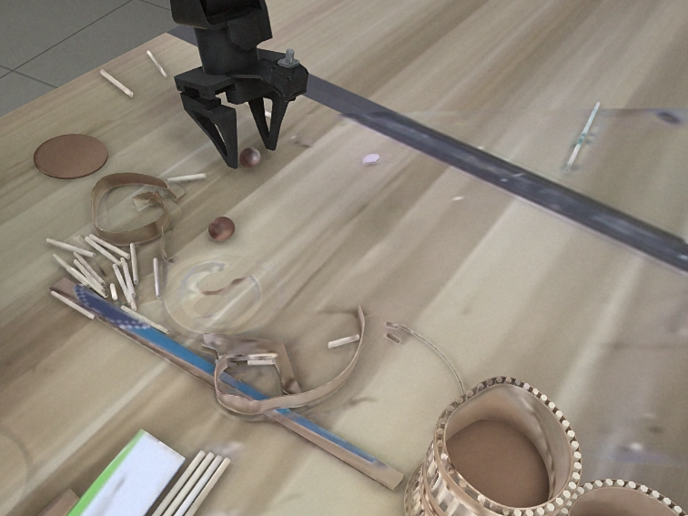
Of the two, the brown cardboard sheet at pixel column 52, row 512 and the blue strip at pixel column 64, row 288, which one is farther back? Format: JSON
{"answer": "blue strip"}

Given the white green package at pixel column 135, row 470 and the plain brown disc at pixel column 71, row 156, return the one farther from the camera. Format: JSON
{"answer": "plain brown disc"}

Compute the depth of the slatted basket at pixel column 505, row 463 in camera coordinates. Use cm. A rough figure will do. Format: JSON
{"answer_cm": 48}

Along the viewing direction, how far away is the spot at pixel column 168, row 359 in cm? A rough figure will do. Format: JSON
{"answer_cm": 57}

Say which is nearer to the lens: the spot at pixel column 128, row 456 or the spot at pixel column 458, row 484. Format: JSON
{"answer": "spot at pixel column 458, row 484"}

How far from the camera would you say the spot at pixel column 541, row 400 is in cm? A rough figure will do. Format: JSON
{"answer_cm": 47}

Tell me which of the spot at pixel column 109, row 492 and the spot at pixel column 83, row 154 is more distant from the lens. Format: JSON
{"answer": "spot at pixel column 83, row 154"}

